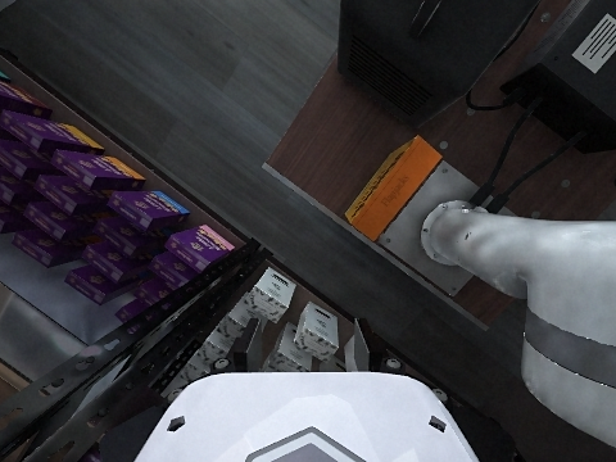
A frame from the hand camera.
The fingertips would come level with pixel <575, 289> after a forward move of 2 centimeters.
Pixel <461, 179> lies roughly 45 centimeters from the fingertips.
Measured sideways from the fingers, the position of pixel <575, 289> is 21 centimeters right.
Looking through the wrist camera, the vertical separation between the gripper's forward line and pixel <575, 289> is 3 centimeters up.
